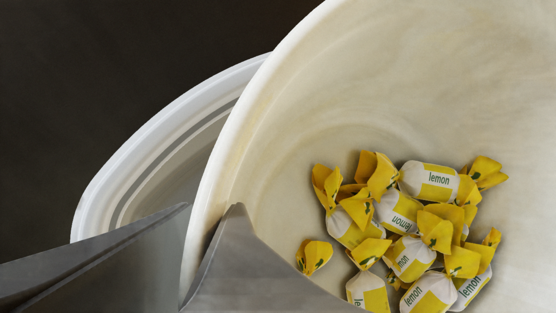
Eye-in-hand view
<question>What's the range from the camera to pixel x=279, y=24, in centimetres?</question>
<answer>26.7 cm</answer>
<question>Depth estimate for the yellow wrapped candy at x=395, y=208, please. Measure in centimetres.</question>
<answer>16.8 cm</answer>
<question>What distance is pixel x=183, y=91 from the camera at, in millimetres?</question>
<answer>243 mm</answer>
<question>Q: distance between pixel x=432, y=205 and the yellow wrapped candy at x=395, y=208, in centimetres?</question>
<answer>1.4 cm</answer>
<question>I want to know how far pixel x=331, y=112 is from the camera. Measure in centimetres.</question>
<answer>16.7 cm</answer>
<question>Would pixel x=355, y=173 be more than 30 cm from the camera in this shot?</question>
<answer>No</answer>
